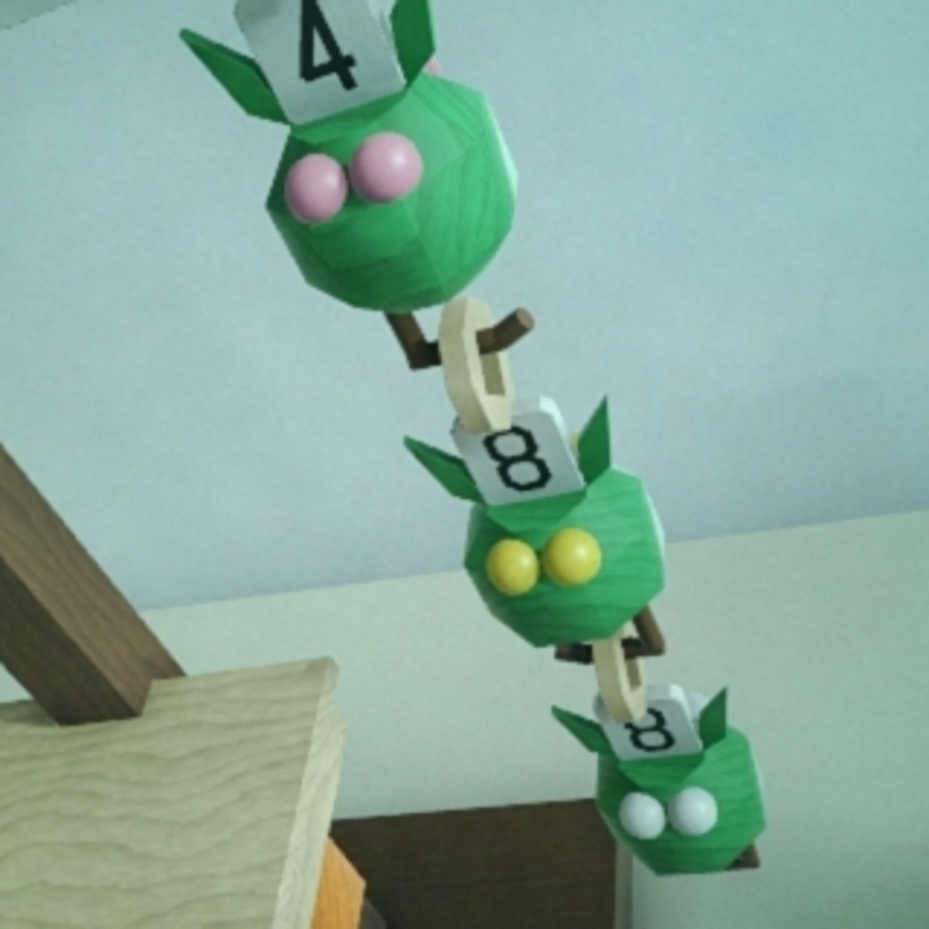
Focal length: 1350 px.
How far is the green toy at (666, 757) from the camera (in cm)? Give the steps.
Physical size ≈ 3.6 cm
Opposite edges: (595, 792), (732, 726)
Size in the image = sqrt((732 - 595)^2 + (792 - 726)^2) = 152 px
Depth = focal length * physical size / size in the image = 1350 * 3.6 / 152 = 32.0 cm
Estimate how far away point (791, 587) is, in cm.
47.0
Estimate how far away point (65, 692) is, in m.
0.322
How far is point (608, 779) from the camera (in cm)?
31.9
